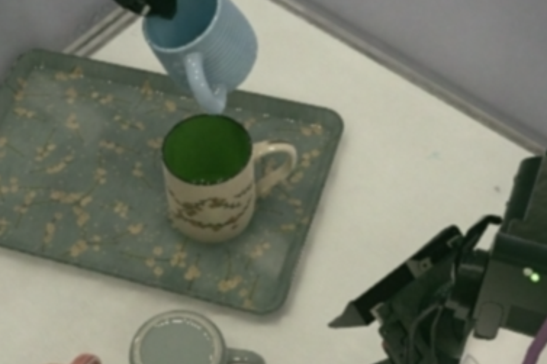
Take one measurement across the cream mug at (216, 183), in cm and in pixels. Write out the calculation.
Physical size ~ 14.5 cm
Endpoints: (194, 240), (240, 123)
Size in pixels = sqrt((240 - 194)**2 + (240 - 123)**2) = 126 px
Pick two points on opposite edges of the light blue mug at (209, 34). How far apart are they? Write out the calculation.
Physical size ~ 9.7 cm
Endpoints: (169, 75), (237, 7)
Size in pixels = sqrt((237 - 169)**2 + (75 - 7)**2) = 96 px
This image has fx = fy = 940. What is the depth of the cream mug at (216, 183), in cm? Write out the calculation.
Depth = focal length * physical size / size in pixels = 940 * 14.5 / 126 = 108.2 cm
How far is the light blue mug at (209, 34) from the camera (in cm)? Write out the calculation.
Depth = focal length * physical size / size in pixels = 940 * 9.7 / 96 = 95.0 cm
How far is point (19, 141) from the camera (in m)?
1.207
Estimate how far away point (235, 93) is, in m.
1.198
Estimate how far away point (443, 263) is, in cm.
67.0
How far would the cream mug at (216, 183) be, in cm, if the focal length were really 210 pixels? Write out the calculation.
Depth = focal length * physical size / size in pixels = 210 * 14.5 / 126 = 24.2 cm
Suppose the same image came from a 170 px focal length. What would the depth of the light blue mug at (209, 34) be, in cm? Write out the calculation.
Depth = focal length * physical size / size in pixels = 170 * 9.7 / 96 = 17.2 cm
